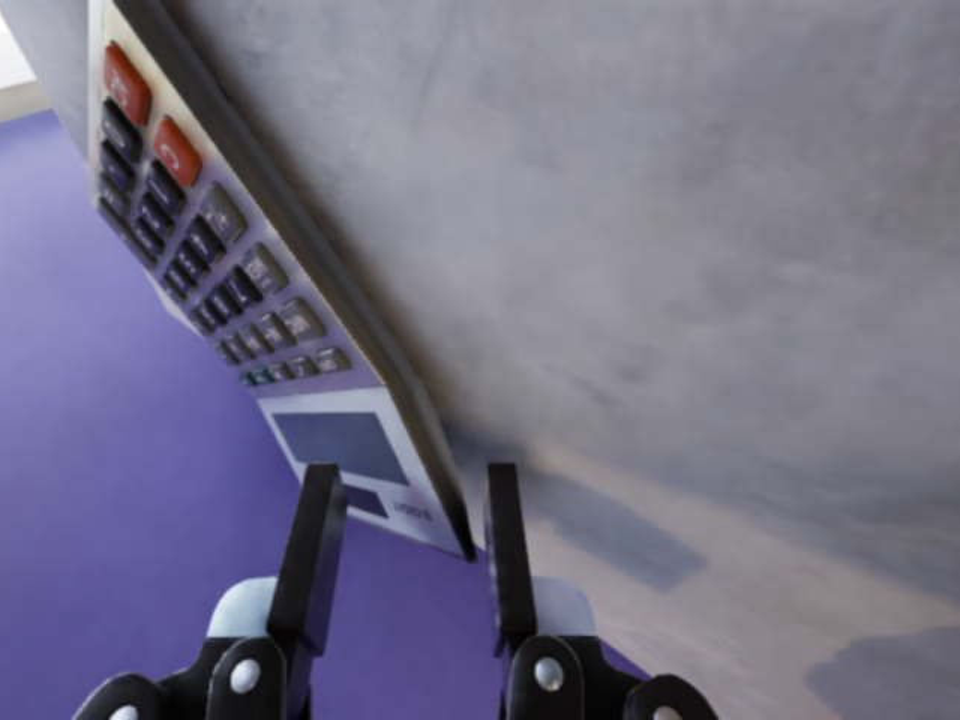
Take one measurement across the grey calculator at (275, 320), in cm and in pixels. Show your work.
Actual size ≈ 13.7 cm
Opposite edges: (88, 44), (431, 548)
Apparent size = √((431 − 88)² + (548 − 44)²) = 610 px
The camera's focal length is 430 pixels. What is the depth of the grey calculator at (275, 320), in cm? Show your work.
Distance from the camera = focal length × actual size ÷ apparent size = 430 × 13.7 ÷ 610 = 9.7 cm
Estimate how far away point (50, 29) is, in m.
0.111
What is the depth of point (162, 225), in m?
0.114
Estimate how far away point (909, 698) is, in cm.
8.6
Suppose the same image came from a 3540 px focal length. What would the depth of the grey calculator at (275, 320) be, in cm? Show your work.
Distance from the camera = focal length × actual size ÷ apparent size = 3540 × 13.7 ÷ 610 = 79.5 cm
